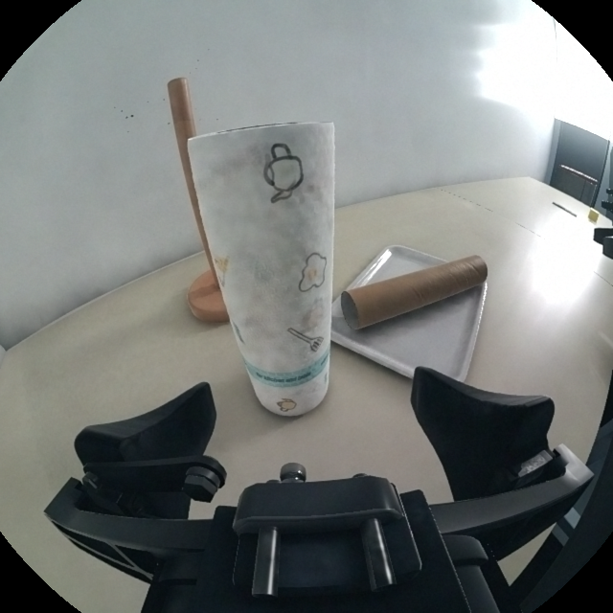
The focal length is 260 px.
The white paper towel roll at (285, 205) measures 2.9 inches across.
